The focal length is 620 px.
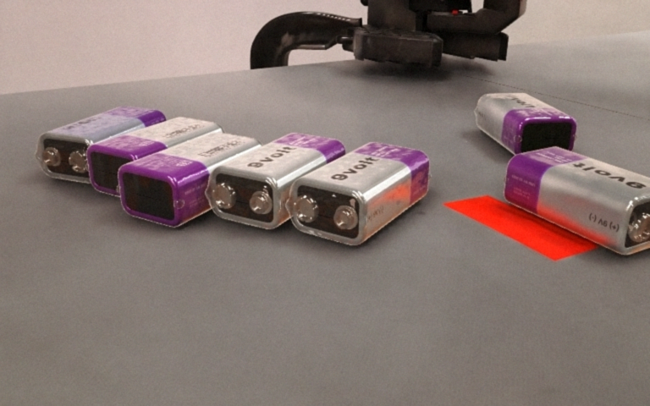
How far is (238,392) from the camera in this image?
0.119 m

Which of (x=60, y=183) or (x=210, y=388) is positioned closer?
(x=210, y=388)

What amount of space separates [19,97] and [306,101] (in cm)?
16.0

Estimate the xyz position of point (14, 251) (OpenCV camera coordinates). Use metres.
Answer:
(-0.086, 0.013, 0.173)

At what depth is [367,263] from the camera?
16.7 cm

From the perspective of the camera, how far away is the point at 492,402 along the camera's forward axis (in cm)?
11.6

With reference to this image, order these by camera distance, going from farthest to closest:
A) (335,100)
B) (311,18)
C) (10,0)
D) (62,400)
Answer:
(10,0) > (311,18) > (335,100) > (62,400)

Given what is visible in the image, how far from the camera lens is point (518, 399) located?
0.384 feet

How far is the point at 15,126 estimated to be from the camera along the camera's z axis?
0.292 metres

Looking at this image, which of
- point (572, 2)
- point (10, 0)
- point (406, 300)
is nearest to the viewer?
point (406, 300)

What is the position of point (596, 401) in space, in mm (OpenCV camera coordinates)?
(51, 37, 117)

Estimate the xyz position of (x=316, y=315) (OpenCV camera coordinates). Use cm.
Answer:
(-0.2, 2.6, 14.3)

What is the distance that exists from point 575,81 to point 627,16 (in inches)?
22.15

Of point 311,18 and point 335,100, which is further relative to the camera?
point 311,18

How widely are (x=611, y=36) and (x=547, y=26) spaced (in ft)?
0.670

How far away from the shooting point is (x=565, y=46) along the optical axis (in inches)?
20.94

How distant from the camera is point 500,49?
40.7cm

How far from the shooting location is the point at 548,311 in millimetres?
145

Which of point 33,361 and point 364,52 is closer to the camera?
point 33,361

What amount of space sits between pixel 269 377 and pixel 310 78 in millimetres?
301

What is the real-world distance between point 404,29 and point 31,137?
0.831ft

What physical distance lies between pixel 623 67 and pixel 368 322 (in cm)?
38.4

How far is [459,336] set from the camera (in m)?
0.136
